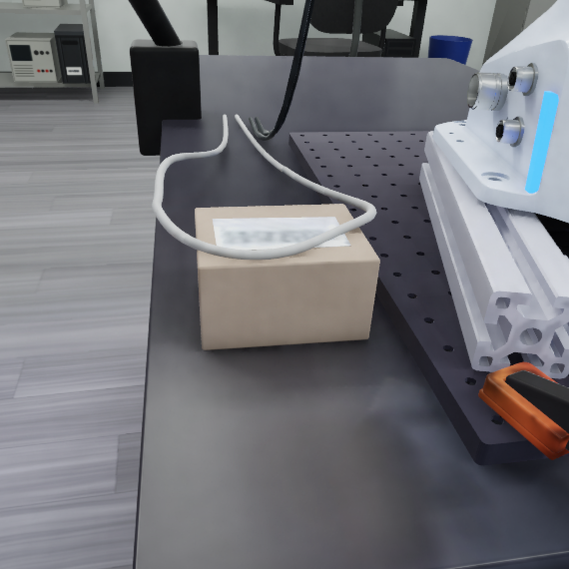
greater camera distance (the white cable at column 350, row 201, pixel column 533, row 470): The white cable at column 350, row 201
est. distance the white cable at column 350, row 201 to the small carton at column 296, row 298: 10.3 centimeters
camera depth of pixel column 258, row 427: 24.5 centimeters
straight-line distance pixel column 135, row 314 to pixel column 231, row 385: 135.2 centimeters
